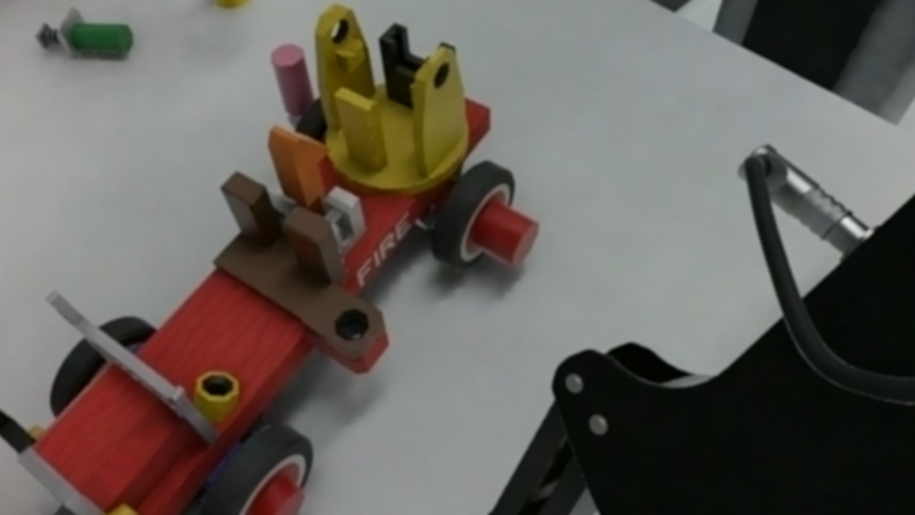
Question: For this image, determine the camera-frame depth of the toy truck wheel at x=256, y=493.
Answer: 23.9 cm

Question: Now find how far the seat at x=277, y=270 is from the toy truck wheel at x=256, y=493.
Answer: 7.8 cm

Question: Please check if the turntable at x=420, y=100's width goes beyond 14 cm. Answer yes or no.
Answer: No

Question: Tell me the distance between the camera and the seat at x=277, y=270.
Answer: 27.7 cm

